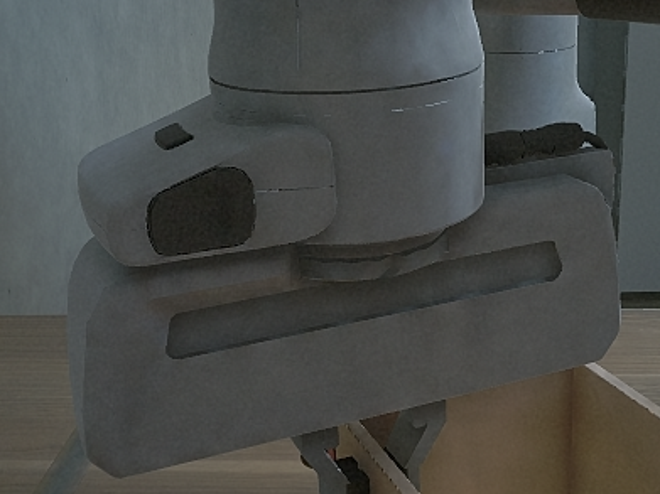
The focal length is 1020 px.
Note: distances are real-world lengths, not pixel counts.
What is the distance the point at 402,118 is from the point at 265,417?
112 millimetres

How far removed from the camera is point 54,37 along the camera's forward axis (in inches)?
45.62

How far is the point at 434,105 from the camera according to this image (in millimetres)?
298

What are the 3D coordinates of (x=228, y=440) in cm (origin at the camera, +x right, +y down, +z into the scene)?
(-3.3, 6.4, 33.6)

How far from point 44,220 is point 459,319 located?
84.6cm

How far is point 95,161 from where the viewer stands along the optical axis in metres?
0.325

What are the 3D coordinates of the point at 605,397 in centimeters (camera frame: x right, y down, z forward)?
(11.3, 6.2, 41.2)

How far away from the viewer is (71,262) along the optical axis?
1.194 meters

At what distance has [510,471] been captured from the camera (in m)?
0.437

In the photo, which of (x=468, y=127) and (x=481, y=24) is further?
(x=481, y=24)

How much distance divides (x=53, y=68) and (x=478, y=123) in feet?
3.015

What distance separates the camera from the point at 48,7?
114.2cm

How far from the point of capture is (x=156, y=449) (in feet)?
1.074

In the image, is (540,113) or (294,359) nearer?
(294,359)

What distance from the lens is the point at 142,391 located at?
1.050ft

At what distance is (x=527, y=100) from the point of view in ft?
3.088

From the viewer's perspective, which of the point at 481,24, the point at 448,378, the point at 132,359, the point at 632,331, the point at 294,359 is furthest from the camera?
the point at 481,24

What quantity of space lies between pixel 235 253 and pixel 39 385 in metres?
0.418

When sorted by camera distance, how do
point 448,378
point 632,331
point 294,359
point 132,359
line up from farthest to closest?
point 632,331, point 448,378, point 294,359, point 132,359

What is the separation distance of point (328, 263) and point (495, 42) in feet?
2.162

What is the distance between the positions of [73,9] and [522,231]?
3.201 ft

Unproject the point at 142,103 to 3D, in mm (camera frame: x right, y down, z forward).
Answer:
(-265, -203, 1465)

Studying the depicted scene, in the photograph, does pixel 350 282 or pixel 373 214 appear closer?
pixel 373 214
